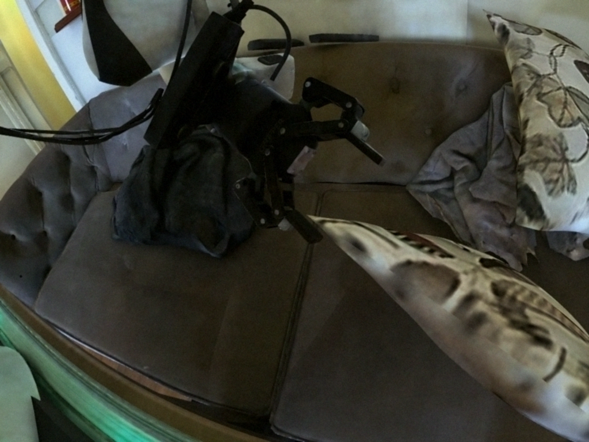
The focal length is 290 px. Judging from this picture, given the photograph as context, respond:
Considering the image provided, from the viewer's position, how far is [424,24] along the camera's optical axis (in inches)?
22.46

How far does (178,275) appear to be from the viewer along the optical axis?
2.054ft

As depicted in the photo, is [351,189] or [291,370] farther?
[351,189]

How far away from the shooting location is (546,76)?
27.6cm

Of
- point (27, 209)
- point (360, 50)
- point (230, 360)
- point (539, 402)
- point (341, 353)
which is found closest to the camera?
point (539, 402)

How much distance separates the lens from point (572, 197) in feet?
0.80

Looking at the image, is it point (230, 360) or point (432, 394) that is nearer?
point (432, 394)

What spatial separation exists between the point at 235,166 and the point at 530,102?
55.7cm

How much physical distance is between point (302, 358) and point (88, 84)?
1.29 meters

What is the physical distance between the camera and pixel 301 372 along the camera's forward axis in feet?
1.51

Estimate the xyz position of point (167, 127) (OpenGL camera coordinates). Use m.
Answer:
(-0.113, 0.083, -0.236)

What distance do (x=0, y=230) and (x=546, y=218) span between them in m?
1.19

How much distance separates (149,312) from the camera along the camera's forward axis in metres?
0.57

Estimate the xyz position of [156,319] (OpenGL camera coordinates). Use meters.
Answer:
(-0.296, -0.210, -0.558)

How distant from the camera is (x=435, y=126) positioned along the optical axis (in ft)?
1.96

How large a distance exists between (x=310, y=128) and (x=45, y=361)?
0.878 feet

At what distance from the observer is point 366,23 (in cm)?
61.4
